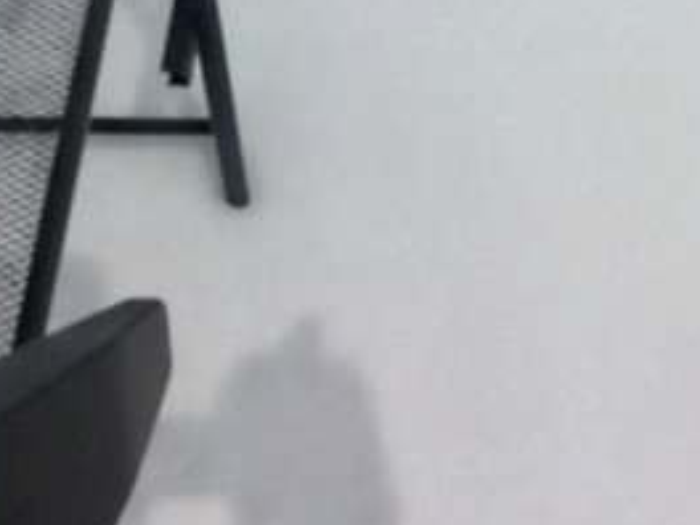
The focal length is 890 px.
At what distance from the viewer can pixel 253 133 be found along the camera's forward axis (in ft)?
1.311

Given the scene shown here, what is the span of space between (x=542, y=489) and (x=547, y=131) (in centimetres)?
15.0

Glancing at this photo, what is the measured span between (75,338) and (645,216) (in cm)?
31.3

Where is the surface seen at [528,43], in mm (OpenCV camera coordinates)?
(83, -102, 403)

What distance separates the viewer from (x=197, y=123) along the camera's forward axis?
1.203 ft

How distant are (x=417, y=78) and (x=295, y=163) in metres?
0.067

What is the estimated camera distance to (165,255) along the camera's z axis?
0.385m

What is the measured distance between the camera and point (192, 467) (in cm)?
35.7

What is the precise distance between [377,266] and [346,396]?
0.173 feet

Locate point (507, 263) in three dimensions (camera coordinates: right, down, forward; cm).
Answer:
(6.6, 0.1, 36.9)

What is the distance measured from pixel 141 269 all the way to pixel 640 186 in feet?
0.690

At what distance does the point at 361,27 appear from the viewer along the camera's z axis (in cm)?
41.3

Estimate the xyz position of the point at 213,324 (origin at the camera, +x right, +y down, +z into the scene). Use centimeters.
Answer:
(-5.1, 2.2, 37.3)

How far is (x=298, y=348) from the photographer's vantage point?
367mm

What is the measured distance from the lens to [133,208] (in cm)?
39.3

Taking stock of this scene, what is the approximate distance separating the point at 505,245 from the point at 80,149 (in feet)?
0.608

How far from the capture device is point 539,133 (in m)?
0.387

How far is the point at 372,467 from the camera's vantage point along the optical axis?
34.9 centimetres
